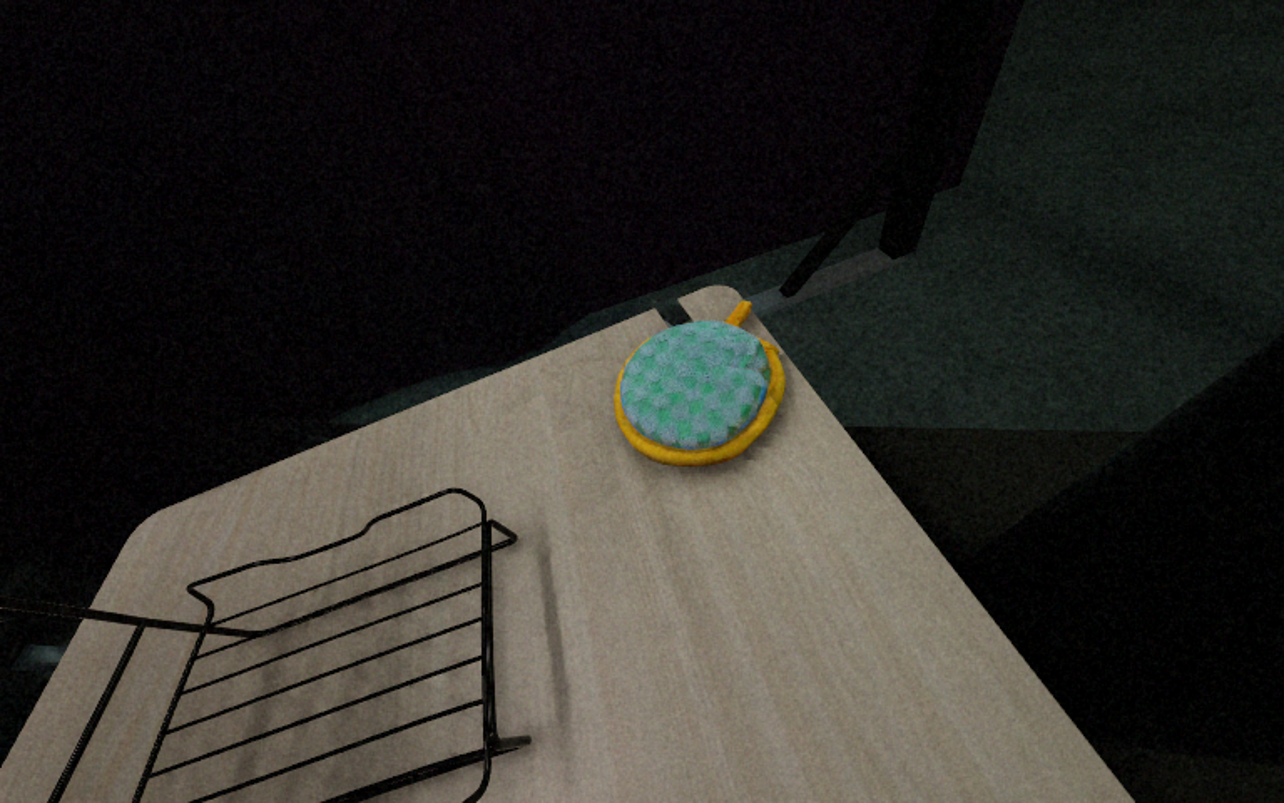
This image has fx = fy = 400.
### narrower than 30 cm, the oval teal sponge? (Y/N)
Y

